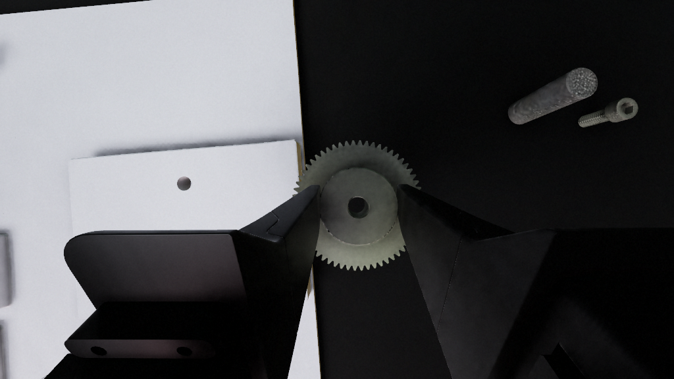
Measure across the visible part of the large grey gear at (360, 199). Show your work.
Real size ≈ 5.8 cm
Edges: (343, 146), (382, 262)
Apparent size = √((382 − 343)² + (262 − 146)²) = 122 px
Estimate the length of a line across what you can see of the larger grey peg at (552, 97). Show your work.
Real size ≈ 1.6 cm
Edges: (547, 84), (557, 109)
Apparent size = √((557 − 547)² + (109 − 84)²) = 27 px
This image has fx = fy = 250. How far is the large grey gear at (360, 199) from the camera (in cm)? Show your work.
Distance from the camera = focal length × real size / apparent size = 250 × 5.8 / 122 = 11.9 cm
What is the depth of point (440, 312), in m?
0.075
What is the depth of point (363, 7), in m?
0.184
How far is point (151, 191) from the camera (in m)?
0.165
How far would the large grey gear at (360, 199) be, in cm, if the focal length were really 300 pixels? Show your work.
Distance from the camera = focal length × real size / apparent size = 300 × 5.8 / 122 = 14.3 cm
